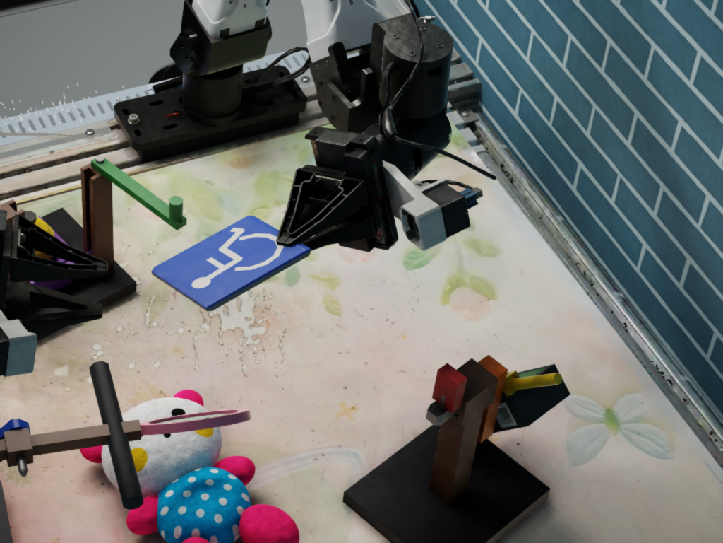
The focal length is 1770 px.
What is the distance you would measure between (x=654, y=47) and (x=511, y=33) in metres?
0.275

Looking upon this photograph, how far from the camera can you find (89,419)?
1.595 metres

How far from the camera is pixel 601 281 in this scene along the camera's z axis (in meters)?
1.823

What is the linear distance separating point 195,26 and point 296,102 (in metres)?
0.174

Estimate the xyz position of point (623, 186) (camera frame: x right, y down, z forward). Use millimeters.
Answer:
(260, -85, 1760)

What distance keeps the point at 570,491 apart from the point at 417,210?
356 mm

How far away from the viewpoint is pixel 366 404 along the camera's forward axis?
163.6 centimetres

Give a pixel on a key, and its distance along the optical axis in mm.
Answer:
(452, 384), 1414 mm

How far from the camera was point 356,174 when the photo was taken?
4.621 ft

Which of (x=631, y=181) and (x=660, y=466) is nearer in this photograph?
(x=660, y=466)

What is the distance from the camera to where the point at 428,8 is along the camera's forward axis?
2061 mm

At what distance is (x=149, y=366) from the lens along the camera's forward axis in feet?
5.398

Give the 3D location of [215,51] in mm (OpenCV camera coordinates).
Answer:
(-145, -218, 1754)

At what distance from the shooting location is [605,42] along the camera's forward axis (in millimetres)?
1719

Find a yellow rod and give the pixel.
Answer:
[537,381]

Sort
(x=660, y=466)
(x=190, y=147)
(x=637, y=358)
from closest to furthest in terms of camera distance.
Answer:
(x=660, y=466) < (x=637, y=358) < (x=190, y=147)

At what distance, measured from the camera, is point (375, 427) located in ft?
5.305

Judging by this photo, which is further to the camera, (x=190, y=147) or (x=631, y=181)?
(x=190, y=147)

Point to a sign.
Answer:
(226, 257)

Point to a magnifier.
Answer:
(111, 428)

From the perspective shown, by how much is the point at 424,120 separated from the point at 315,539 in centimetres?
37.1
